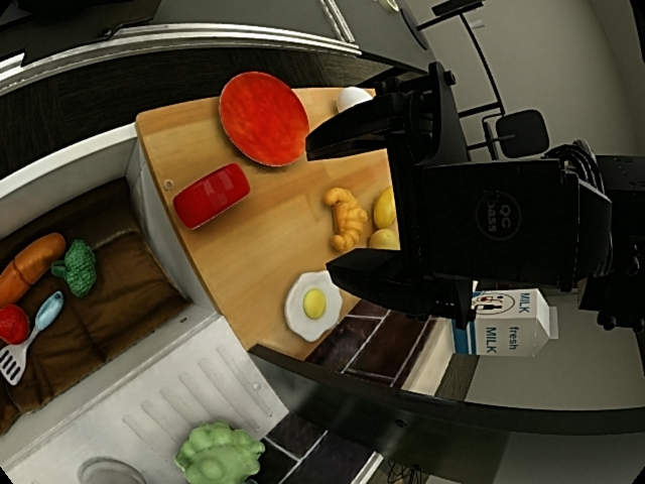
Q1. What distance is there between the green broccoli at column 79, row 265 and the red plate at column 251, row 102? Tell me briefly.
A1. Straight line: 208 mm.

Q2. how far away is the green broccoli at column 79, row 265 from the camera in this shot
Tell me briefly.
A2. Approximately 162 mm.

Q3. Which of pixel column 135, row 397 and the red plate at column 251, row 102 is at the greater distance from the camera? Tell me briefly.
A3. the red plate at column 251, row 102

